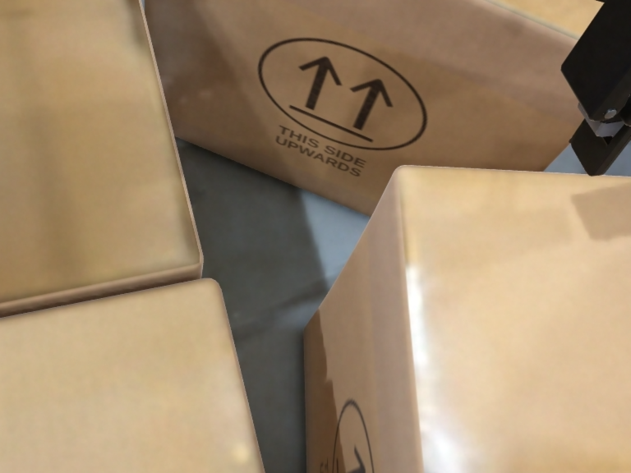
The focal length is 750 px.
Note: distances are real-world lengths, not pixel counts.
Measure the straight-line distance from the spot at (309, 219) to the spot at (487, 166). -> Around 7.8 in.
Depth to the spot at (196, 95), please. -> Around 25.8 in.
For this image, determine the depth of the spot at (309, 219). -> Around 28.7 in.
How much farther away does the spot at (229, 238) sit than the spot at (487, 166)? -> Around 4.3 in.
Tell me how much more distant the spot at (198, 126) is than the spot at (474, 436). -> Around 14.2 in.
distance camera the spot at (454, 43) -> Around 19.4 in.
Taking depth into account, what's the distance between the spot at (198, 126) and the spot at (454, 43)? -> Around 11.4 in.
